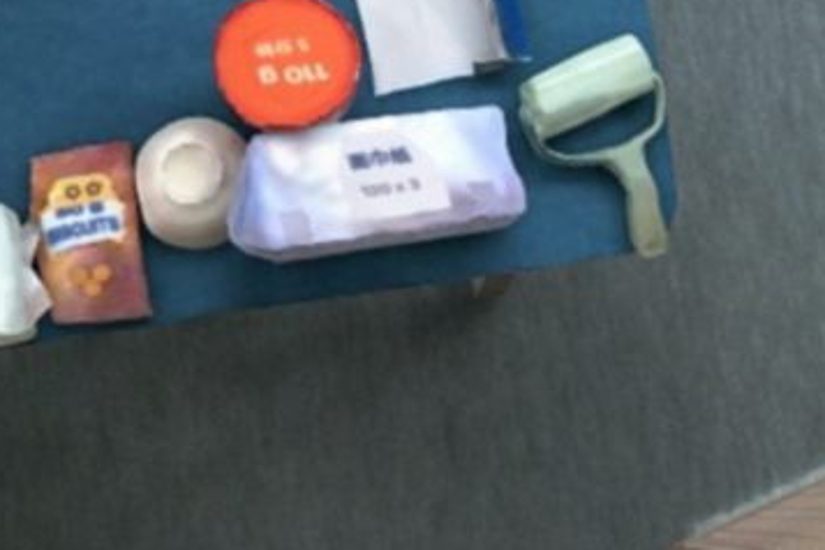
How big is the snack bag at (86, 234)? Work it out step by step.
Real size ≈ 15.2 cm
Endpoints: (76, 148), (97, 320)
Size in the image = √((97 - 76)² + (320 - 148)²) = 173 px
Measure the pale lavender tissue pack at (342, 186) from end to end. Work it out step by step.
Real size ≈ 23.2 cm
Endpoints: (231, 204), (510, 161)
Size in the image = √((510 - 231)² + (204 - 161)²) = 282 px
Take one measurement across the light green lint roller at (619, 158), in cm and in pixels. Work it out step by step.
Real size ≈ 18.8 cm
Endpoints: (569, 57), (665, 250)
Size in the image = √((665 - 569)² + (250 - 57)²) = 216 px
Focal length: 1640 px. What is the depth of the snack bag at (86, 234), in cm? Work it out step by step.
Distance = focal length · real size / size in the image = 1640 · 15.2 / 173 = 144.1 cm
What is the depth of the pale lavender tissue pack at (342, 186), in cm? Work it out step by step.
Distance = focal length · real size / size in the image = 1640 · 23.2 / 282 = 134.9 cm
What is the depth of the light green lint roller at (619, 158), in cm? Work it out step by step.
Distance = focal length · real size / size in the image = 1640 · 18.8 / 216 = 142.7 cm
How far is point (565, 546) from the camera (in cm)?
213.2
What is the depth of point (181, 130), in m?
1.411
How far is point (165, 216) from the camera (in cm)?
139.1
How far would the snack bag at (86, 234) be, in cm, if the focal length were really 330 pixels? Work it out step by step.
Distance = focal length · real size / size in the image = 330 · 15.2 / 173 = 29.0 cm
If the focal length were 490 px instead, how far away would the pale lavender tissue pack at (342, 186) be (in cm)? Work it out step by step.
Distance = focal length · real size / size in the image = 490 · 23.2 / 282 = 40.3 cm
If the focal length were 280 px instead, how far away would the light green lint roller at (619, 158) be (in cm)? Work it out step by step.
Distance = focal length · real size / size in the image = 280 · 18.8 / 216 = 24.4 cm
